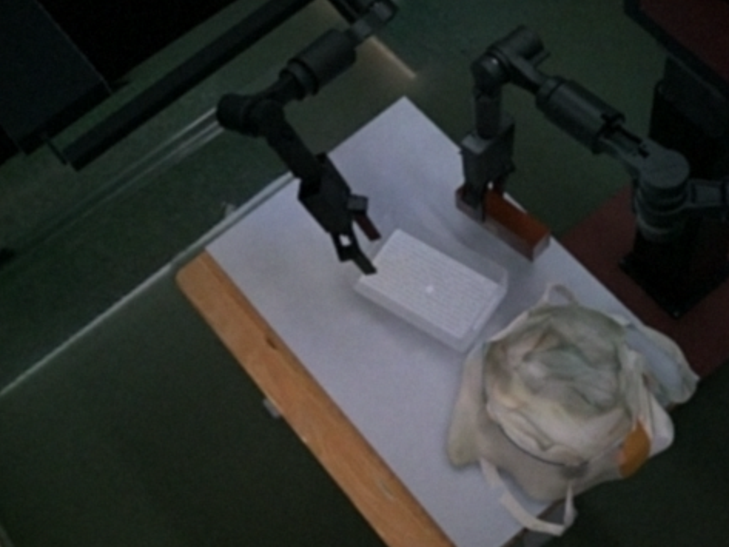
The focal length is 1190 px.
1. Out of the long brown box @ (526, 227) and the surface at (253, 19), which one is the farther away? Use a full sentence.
As for the long brown box @ (526, 227) and the surface at (253, 19), the farther away is the long brown box @ (526, 227).
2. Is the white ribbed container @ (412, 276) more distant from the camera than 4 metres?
No.
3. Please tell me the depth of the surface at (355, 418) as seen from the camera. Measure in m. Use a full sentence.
In camera coordinates, the surface at (355, 418) has a depth of 2.10 metres.
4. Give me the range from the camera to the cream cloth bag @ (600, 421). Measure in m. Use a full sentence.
Measured from the camera, the cream cloth bag @ (600, 421) is 2.01 metres away.
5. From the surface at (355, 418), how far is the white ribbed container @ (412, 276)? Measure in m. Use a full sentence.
A string stretched from the surface at (355, 418) to the white ribbed container @ (412, 276) would measure 0.29 metres.
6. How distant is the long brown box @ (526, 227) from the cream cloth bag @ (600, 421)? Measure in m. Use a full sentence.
In the real scene, the cream cloth bag @ (600, 421) and the long brown box @ (526, 227) are separated by 0.35 metres, point to point.
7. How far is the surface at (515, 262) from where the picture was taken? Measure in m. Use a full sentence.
The distance between the lens and the surface at (515, 262) is 2.18 metres.
